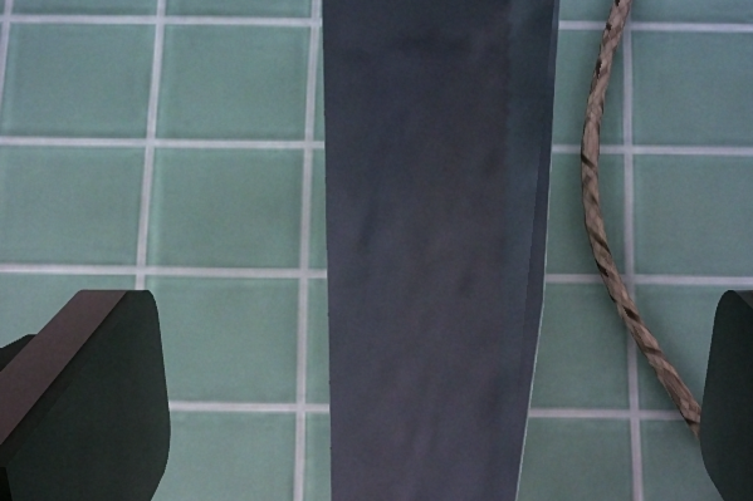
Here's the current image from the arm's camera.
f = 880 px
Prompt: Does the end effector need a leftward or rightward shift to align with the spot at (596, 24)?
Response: Right

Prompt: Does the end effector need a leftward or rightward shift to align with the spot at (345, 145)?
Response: Left

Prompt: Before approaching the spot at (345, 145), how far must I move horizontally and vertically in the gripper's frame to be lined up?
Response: Left 1.1 centimeters; up 2.0 centimeters

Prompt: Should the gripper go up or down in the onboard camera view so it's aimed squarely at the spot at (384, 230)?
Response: Up

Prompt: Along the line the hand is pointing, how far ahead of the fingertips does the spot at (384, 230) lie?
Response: 1.8 centimeters

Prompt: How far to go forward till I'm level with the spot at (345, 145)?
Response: 2.5 centimeters

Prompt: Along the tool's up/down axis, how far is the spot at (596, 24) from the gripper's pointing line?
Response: Up 2.2 centimeters

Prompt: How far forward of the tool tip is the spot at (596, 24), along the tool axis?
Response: 19.0 centimeters

